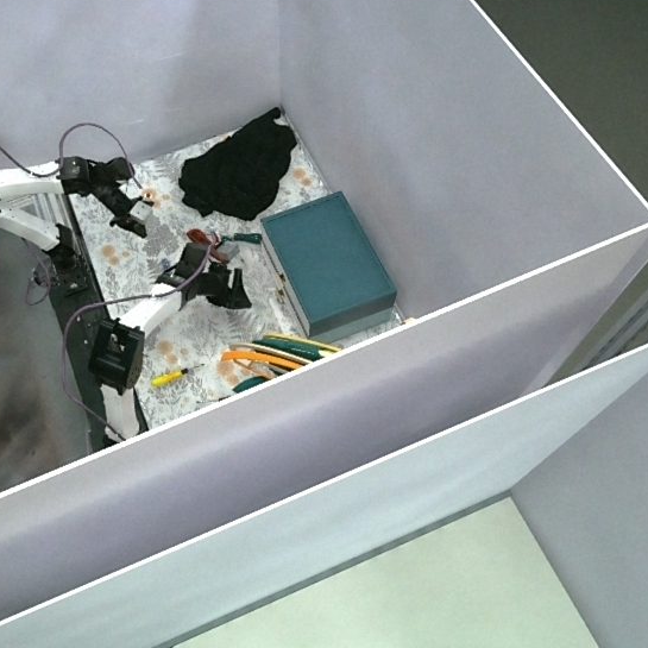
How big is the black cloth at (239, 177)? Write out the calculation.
Real size ≈ 39.0 cm
Endpoints: (189, 207), (297, 143)
Size in the image = √((297 − 189)² + (207 − 143)²) = 126 px
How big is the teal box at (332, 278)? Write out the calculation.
Real size ≈ 36.3 cm
Endpoints: (304, 203), (353, 334)
Size in the image = √((353 − 304)² + (334 − 203)²) = 140 px
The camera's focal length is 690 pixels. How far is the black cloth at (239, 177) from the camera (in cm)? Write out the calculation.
Depth = focal length × real size ÷ size in the image = 690 × 39.0 ÷ 126 = 213.6 cm
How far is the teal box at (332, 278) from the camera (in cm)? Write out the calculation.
Depth = focal length × real size ÷ size in the image = 690 × 36.3 ÷ 140 = 178.9 cm
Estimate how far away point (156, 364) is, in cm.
181.6
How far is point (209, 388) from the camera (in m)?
1.773
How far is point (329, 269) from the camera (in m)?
1.721
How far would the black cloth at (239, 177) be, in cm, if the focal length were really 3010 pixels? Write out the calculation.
Depth = focal length × real size ÷ size in the image = 3010 × 39.0 ÷ 126 = 931.7 cm
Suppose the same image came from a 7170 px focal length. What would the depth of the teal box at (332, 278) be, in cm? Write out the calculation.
Depth = focal length × real size ÷ size in the image = 7170 × 36.3 ÷ 140 = 1859.1 cm
